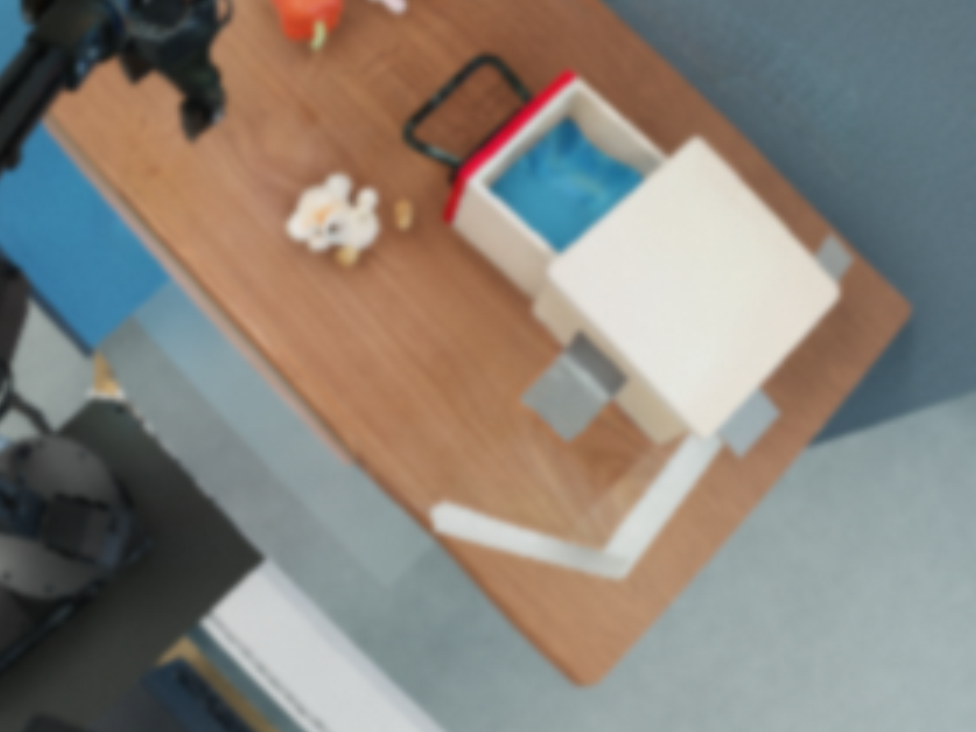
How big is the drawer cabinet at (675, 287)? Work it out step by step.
Physical size ≈ 14.9 cm
Endpoints: (606, 213), (762, 380)
Size in pixels = √((762 − 606)² + (380 − 213)²) = 229 px
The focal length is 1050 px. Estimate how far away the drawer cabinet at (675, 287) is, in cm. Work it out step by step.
Depth = focal length × physical size ÷ size in pixels = 1050 × 14.9 ÷ 229 = 68.3 cm
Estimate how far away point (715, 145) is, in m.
0.834
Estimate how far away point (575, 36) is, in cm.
84.0
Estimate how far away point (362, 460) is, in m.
0.711
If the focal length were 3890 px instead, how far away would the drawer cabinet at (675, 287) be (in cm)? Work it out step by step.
Depth = focal length × physical size ÷ size in pixels = 3890 × 14.9 ÷ 229 = 253.1 cm
